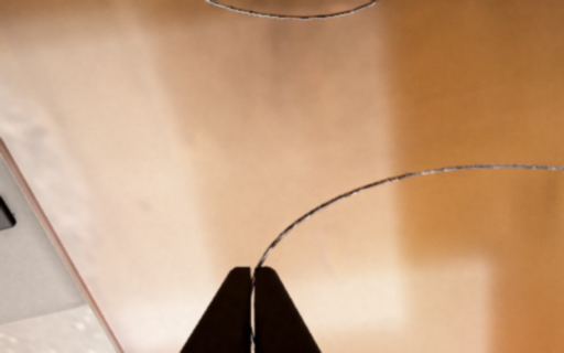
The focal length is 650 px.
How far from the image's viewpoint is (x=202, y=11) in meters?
0.115

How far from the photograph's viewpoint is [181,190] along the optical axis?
13.5 cm

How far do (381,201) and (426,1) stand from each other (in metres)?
0.043

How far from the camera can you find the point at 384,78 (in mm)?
122

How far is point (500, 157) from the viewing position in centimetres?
13.2

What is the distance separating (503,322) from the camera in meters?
0.158

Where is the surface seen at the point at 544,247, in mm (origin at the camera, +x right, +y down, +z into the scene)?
(59, 16, 145)

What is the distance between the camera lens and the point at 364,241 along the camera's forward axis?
5.65 inches

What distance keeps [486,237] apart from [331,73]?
0.053 m

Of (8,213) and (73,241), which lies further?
(8,213)

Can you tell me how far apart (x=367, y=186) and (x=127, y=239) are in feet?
0.212

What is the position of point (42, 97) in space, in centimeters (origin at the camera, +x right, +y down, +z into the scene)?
(-4.5, -1.5, 12.3)

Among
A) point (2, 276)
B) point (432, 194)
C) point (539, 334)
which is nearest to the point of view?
point (432, 194)

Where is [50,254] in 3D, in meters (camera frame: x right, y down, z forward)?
(-0.229, 0.077, 0.645)

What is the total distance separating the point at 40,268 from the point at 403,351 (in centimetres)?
56.1

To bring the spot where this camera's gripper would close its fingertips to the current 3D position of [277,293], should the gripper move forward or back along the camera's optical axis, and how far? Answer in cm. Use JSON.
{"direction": "back", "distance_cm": 1.7}

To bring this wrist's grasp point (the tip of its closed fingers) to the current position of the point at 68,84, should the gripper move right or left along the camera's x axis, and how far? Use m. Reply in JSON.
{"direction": "left", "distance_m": 0.035}

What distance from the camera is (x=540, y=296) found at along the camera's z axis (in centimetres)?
15.3

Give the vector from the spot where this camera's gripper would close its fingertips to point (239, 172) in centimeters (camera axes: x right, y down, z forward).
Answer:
(-0.4, -2.1, 1.9)

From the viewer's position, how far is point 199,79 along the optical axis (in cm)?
12.2

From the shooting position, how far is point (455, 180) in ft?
0.443

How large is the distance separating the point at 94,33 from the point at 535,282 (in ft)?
0.363

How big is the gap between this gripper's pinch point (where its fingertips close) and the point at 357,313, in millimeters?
49

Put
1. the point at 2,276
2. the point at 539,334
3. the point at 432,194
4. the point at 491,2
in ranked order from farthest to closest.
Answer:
the point at 2,276 → the point at 539,334 → the point at 432,194 → the point at 491,2

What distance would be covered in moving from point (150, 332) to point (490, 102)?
9.4 centimetres

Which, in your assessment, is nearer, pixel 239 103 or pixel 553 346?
pixel 239 103

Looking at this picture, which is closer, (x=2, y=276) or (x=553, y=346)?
(x=553, y=346)
